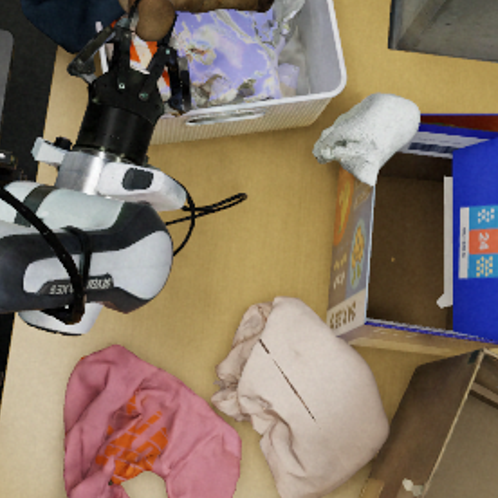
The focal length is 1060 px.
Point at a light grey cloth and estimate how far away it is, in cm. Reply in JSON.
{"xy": [367, 127], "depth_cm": 118.7}
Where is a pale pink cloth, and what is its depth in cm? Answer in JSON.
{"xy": [282, 378], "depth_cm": 127.9}
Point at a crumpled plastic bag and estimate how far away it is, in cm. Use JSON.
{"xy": [289, 4], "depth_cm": 133.6}
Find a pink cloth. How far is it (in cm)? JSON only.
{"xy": [107, 406], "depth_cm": 130.5}
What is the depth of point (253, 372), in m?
1.292
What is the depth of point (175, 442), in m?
1.317
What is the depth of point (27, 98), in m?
2.238
